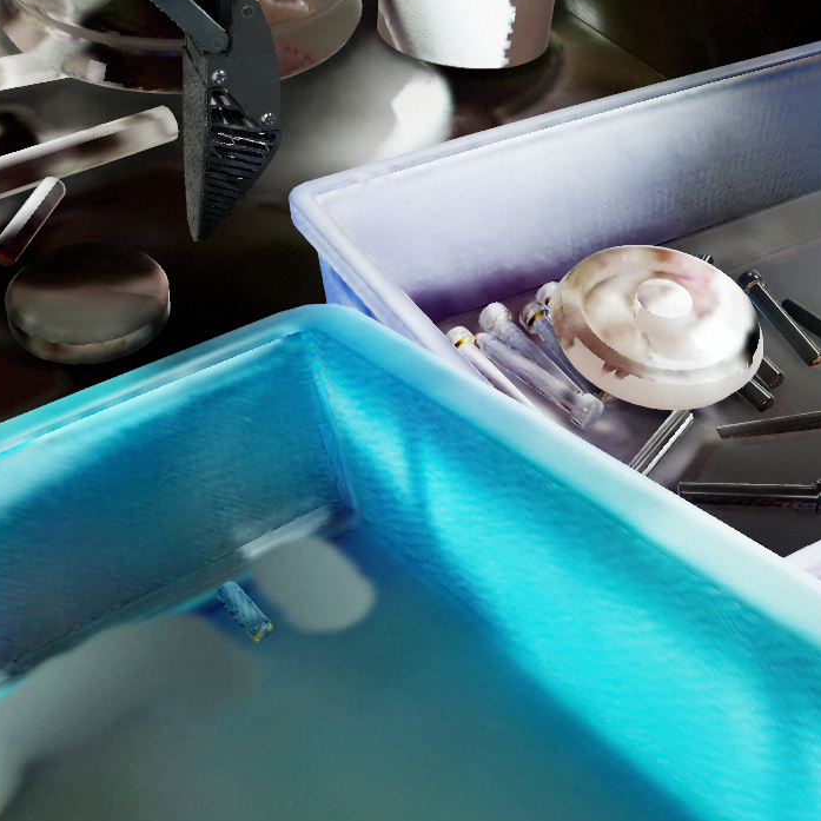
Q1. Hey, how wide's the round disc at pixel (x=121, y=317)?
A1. My estimate is 0.055 metres.

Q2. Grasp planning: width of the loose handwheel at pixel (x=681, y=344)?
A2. 0.073 metres, roughly.

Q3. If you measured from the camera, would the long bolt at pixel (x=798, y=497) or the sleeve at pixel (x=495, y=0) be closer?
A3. The long bolt is closer.

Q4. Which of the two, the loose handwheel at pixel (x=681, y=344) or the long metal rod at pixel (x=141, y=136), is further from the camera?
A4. The farther one is the long metal rod.

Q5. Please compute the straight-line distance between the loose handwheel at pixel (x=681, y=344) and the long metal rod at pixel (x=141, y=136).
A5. approx 0.248 metres

